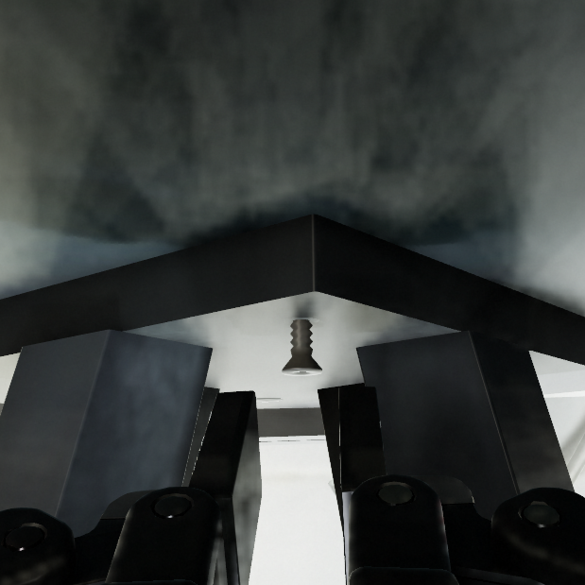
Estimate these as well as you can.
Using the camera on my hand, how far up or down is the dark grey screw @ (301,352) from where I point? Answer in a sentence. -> In the wrist view, the vertical jog that puts the tool tip in line with the dark grey screw @ (301,352) is 13 mm up.
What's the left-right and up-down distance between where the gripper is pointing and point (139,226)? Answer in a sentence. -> The in-plane displacement between the gripper axis and point (139,226) amounts to 28 mm to the left and 38 mm up.
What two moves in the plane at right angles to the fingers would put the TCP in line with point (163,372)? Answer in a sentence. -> Getting the TCP in line with point (163,372) takes 30 mm to the left and 2 mm up.
